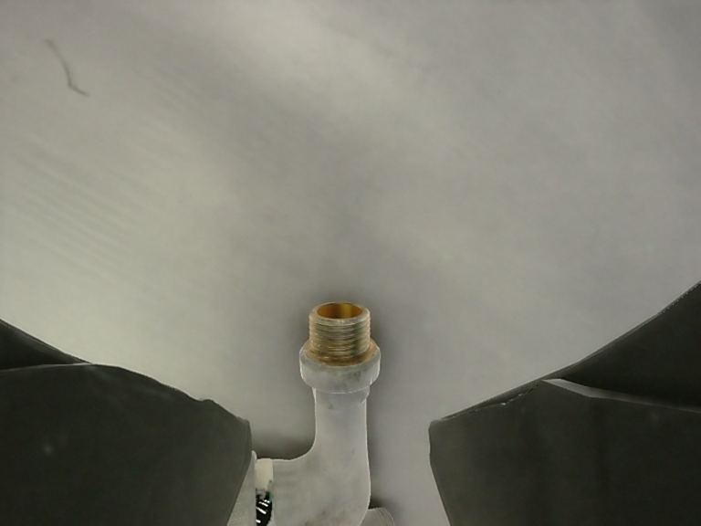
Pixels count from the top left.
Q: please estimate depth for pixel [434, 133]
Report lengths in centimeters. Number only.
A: 11.3
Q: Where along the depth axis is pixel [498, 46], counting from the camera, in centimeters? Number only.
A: 11.0
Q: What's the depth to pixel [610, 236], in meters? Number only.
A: 0.128
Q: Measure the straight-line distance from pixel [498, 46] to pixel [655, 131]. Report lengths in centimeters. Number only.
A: 7.2
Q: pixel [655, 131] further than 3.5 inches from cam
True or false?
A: True
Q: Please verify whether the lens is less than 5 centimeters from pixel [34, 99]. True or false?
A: False
